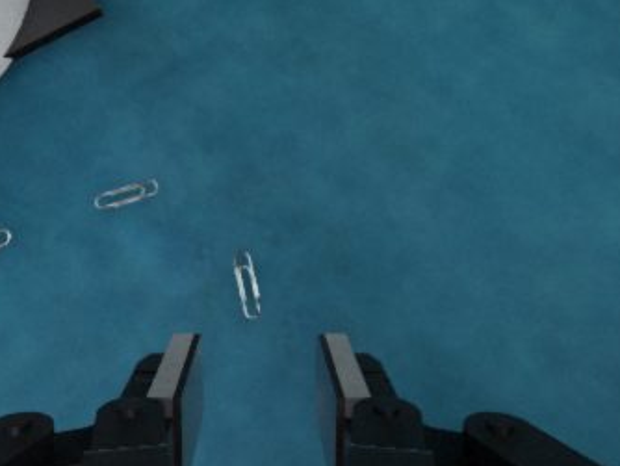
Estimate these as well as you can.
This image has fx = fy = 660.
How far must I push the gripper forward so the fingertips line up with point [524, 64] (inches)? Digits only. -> 5.7
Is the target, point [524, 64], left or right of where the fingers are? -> right
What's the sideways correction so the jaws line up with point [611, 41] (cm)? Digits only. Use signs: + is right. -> 15.2
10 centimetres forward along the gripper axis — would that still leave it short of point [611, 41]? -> Yes.
